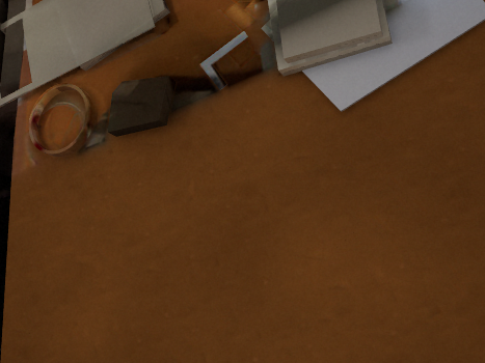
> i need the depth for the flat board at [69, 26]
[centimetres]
The flat board at [69, 26] sits about 79.9 cm away.
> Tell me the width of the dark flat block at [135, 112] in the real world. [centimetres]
Approximately 7.3 cm.
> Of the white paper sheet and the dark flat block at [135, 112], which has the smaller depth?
The white paper sheet is closer.
